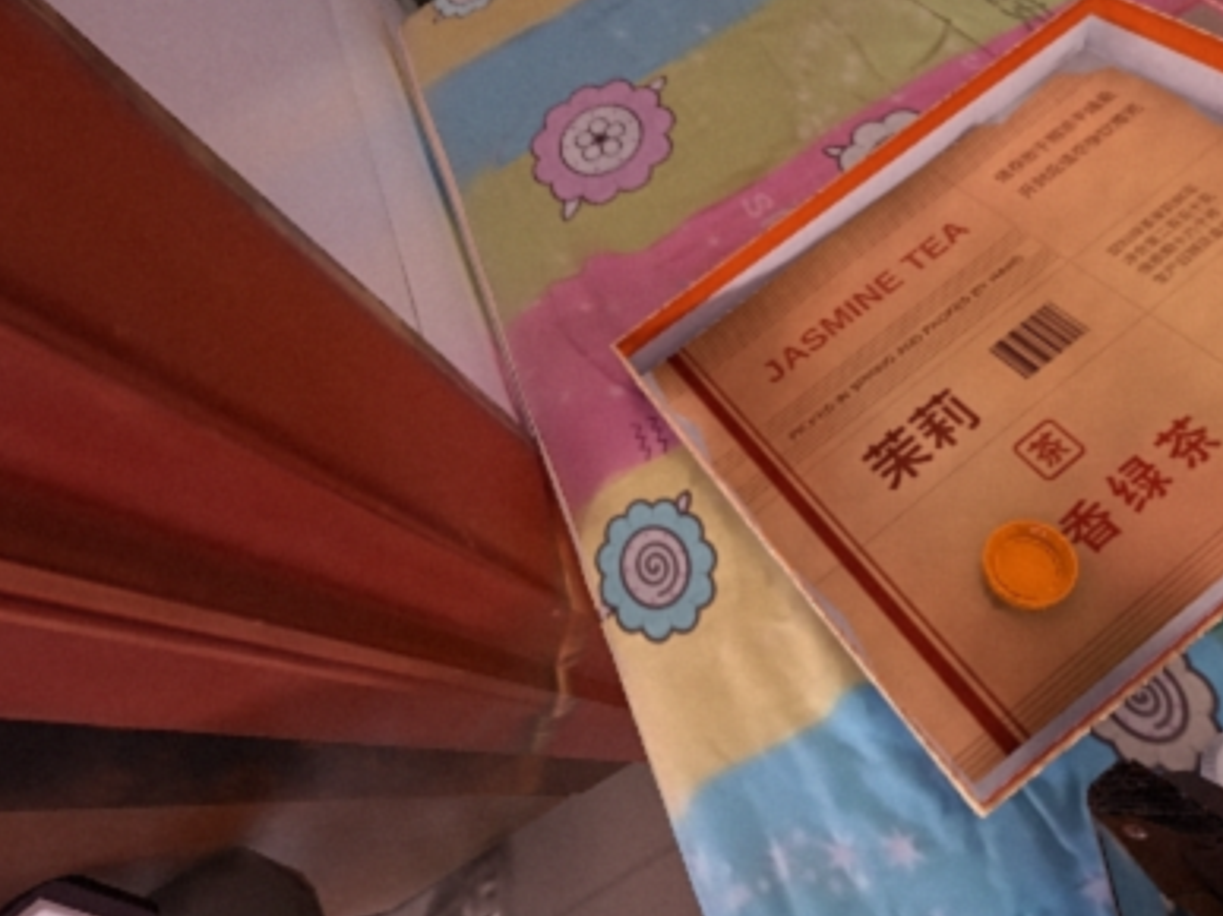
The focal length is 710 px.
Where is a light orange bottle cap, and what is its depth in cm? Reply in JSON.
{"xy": [1031, 582], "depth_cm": 26.2}
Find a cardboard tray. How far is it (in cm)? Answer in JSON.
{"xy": [1063, 206], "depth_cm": 33.5}
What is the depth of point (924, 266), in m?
0.340
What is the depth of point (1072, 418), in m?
0.288
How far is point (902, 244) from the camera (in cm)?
34.9
